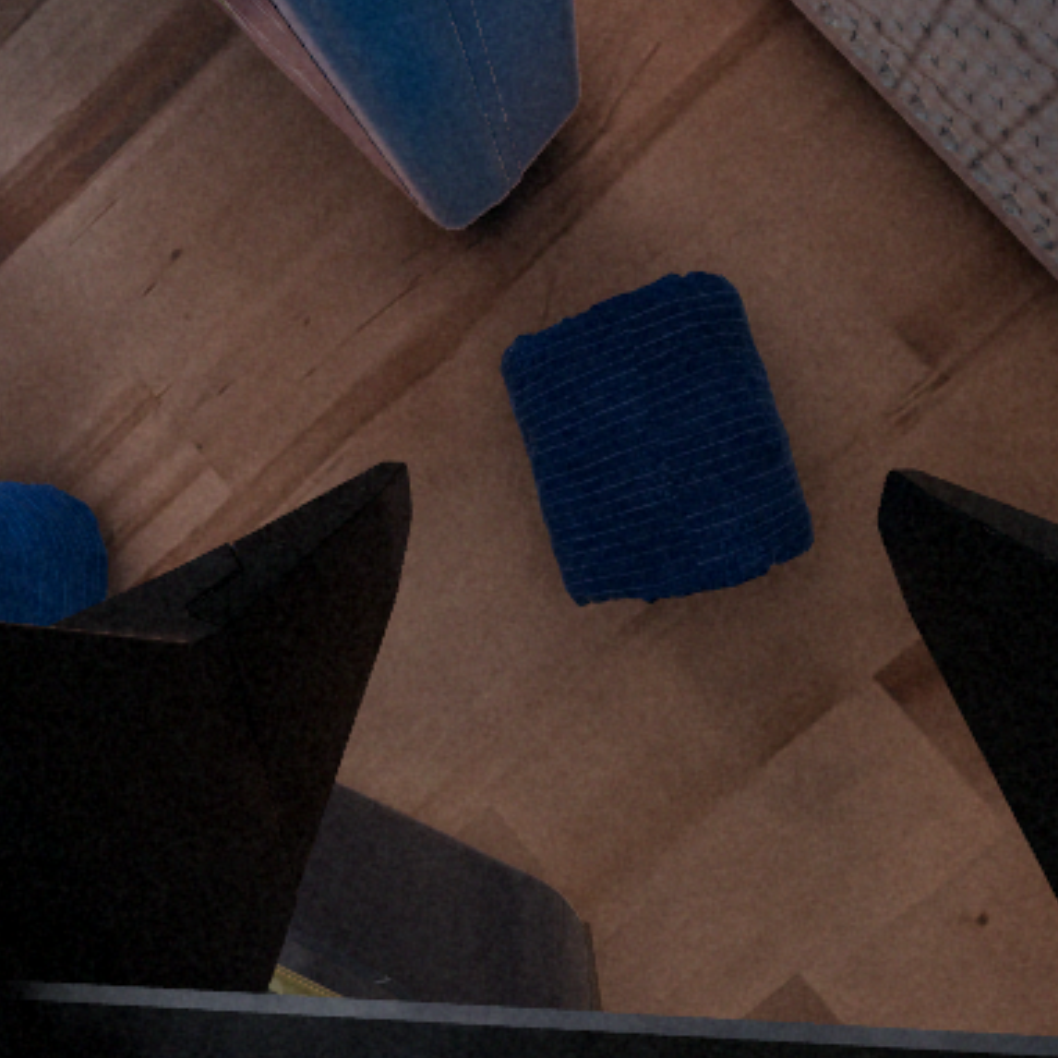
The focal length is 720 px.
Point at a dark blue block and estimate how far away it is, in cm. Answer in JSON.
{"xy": [652, 430], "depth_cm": 12.0}
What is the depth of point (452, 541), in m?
0.173
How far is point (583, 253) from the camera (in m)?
0.171
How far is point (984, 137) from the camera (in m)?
0.141
